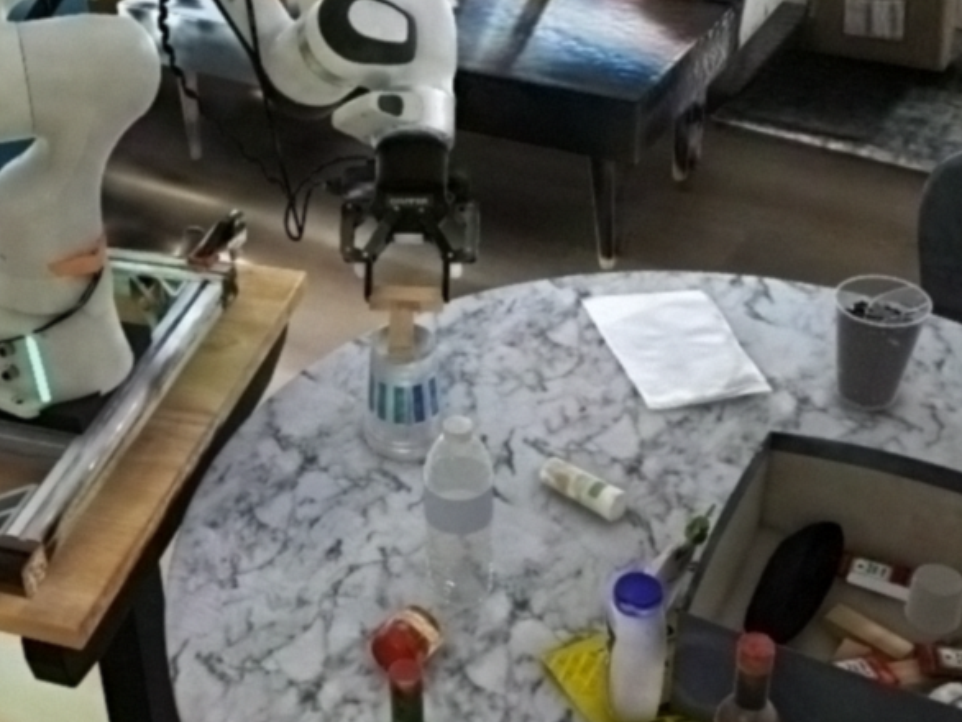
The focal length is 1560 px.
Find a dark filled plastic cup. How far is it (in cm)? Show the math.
Position in the image: (872, 371)
Edges: (883, 276), (883, 408)
Size in the image = 408 - 276 = 132 px
Physical size ~ 14.1 cm
Depth = focal length * physical size / size in the image = 1560 * 14.1 / 132 = 166.6 cm
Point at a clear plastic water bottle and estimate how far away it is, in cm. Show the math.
Position in the image: (452, 479)
Edges: (425, 520), (494, 520)
Size in the image = 494 - 425 = 69 px
Physical size ~ 6.2 cm
Depth = focal length * physical size / size in the image = 1560 * 6.2 / 69 = 140.2 cm
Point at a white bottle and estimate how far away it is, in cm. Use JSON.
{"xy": [641, 660], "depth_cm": 127.2}
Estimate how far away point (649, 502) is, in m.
1.566
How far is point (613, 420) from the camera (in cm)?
168.1
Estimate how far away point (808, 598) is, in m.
1.363
